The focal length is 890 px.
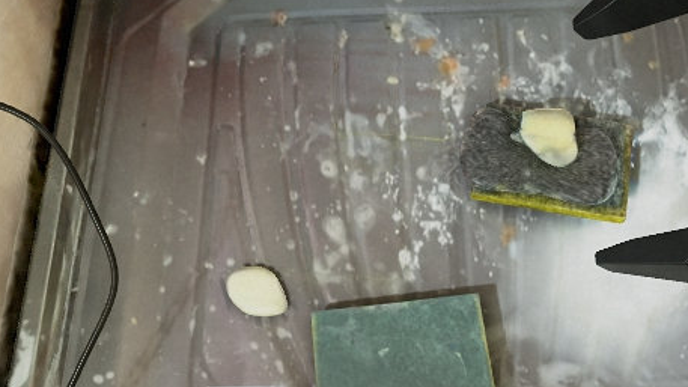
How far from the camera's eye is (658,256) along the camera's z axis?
25.6 cm

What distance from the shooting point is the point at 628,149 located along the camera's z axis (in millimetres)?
614

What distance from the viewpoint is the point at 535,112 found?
0.61m

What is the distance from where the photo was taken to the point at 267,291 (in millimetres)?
600

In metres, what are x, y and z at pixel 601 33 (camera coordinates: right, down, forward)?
(0.094, -0.058, 0.316)

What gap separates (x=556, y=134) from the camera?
1.976 feet

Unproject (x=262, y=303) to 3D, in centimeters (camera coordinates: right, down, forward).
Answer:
(-5.4, 7.3, 59.8)

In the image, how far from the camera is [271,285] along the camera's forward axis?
1.975 feet

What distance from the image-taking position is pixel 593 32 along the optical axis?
31.6cm

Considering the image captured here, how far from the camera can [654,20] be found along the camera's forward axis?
1.015ft

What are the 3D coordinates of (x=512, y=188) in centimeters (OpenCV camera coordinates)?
(11.6, -0.3, 60.7)

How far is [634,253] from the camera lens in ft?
0.86

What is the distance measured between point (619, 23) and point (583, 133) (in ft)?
1.03
